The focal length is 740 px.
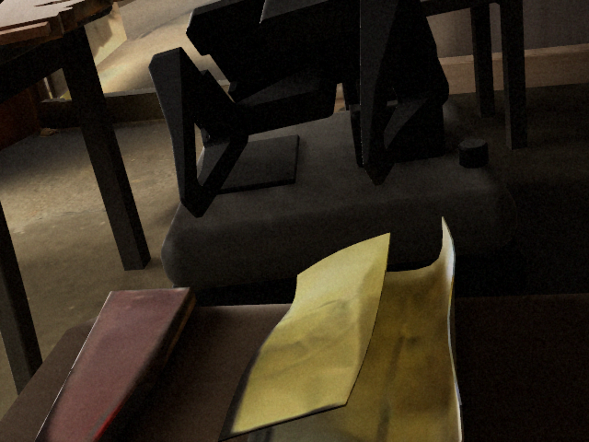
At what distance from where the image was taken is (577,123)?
63.83 inches

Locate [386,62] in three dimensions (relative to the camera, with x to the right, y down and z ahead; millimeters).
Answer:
(38, -64, 301)

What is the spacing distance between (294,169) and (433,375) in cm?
86.7

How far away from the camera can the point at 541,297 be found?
273mm

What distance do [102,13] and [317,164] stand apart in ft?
1.333

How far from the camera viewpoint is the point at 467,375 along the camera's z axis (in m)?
0.242

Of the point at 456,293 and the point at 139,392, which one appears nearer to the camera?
the point at 139,392

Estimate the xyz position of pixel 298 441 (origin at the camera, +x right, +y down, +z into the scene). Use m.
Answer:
(0.001, 0.066, 0.221)

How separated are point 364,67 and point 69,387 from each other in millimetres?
167

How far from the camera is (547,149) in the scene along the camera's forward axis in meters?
1.518

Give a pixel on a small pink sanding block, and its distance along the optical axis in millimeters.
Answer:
(146, 331), 283 millimeters

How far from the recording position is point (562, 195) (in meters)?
1.318

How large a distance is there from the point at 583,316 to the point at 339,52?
182 mm

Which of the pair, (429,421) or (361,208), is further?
(361,208)

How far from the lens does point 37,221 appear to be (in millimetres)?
1640

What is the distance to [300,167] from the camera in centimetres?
111.8

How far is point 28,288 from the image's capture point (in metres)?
1.357

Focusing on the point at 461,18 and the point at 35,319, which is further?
the point at 461,18
